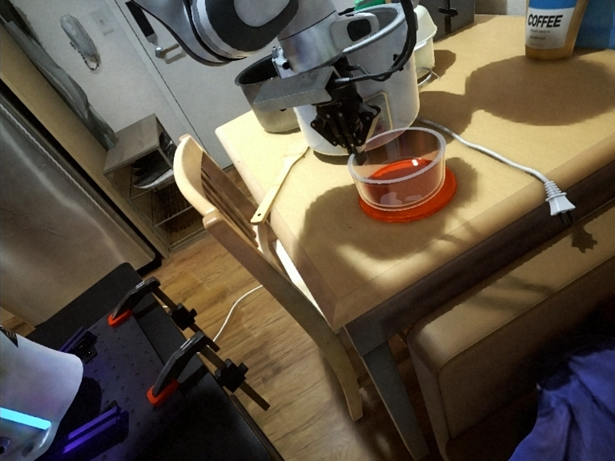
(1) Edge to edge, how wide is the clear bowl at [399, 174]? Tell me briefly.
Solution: Measured across, the clear bowl at [399, 174] comes to 14.6 centimetres.
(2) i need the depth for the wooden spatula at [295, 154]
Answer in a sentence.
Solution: From the viewpoint of this photo, the wooden spatula at [295, 154] is 79.0 centimetres away.
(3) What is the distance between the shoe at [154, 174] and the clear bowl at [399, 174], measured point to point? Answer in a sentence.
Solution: In the real scene, the shoe at [154, 174] and the clear bowl at [399, 174] are separated by 164.5 centimetres, point to point.
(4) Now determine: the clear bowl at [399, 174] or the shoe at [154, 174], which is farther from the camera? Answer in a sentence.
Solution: Of the clear bowl at [399, 174] and the shoe at [154, 174], the camera is farther from the shoe.
